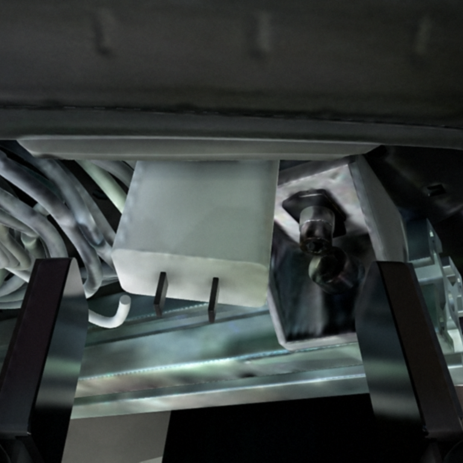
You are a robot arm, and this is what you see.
Operator: If the gripper moves 0.018 metres in the direction it points, is it still short of the white charger, or not?
Robot: No
Operator: How far must the end effector move forward until its tips are level with the surface at (329, 204)? In m, please. A rough figure will do.
Robot: Looks like 0.04 metres.
Operator: Is the surface at (306, 413) within a radius of 0.3 metres around the gripper fingertips?
Robot: Yes
Operator: How far do I need to slide sideways to line up with the white charger? In m, please. A rough figure will do.
Robot: 0.01 metres to the left.
